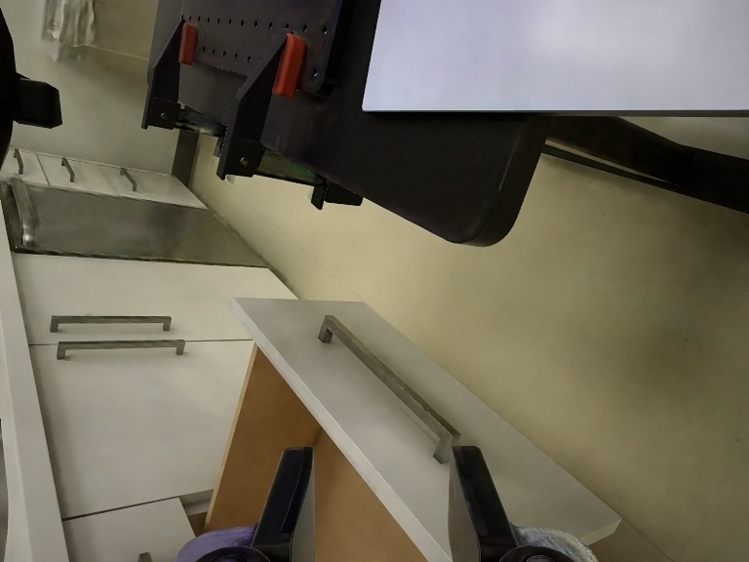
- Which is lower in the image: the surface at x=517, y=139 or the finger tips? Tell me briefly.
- The finger tips are lower in the image.
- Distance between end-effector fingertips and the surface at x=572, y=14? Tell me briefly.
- roughly 17.9 centimetres
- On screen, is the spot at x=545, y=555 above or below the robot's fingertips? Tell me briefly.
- In the shot, the spot at x=545, y=555 is below the robot's fingertips.
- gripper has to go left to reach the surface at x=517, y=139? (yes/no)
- no
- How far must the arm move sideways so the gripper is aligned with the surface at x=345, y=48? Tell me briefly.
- That's 1.9 centimetres to the left.
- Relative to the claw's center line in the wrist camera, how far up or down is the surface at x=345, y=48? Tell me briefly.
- Roughly 15.2 centimetres up.
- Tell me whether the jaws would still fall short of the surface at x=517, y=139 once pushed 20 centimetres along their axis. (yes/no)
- no
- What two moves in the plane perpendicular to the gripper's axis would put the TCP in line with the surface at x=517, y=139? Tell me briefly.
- Shift 5.8 centimetres to the right and 8.7 centimetres up.
